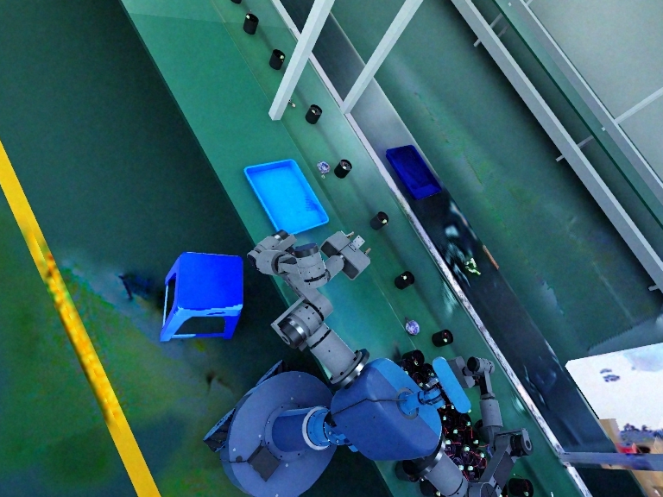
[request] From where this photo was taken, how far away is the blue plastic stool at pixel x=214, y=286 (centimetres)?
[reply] ~172 centimetres
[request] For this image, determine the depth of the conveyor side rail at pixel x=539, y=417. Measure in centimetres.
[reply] ~187 centimetres
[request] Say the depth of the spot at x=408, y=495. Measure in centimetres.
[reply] ~139 centimetres
